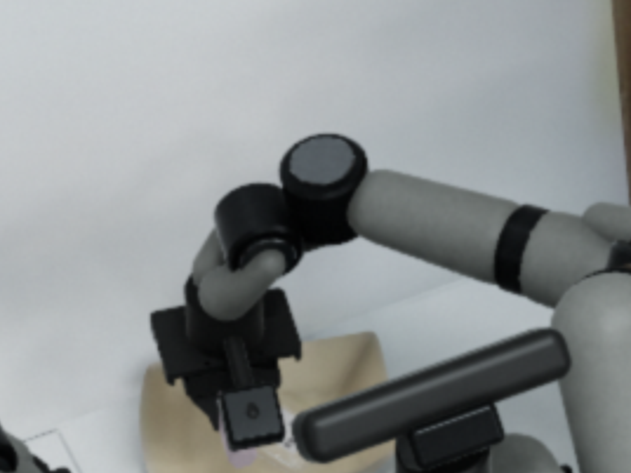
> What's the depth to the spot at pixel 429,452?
345 centimetres
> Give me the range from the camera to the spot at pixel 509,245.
394 centimetres
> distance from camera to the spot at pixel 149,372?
426 centimetres
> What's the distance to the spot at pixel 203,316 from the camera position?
407 centimetres
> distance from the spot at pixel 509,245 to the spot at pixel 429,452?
51 centimetres
